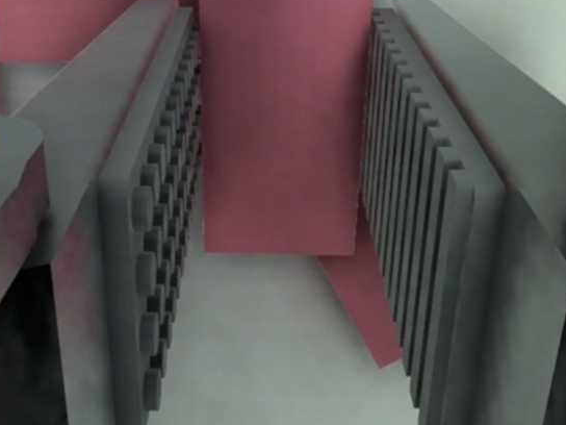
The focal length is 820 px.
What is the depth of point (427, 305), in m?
0.062
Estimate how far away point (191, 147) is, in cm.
9.2
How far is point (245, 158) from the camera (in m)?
0.104
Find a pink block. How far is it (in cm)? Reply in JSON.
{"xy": [308, 39], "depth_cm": 9.7}
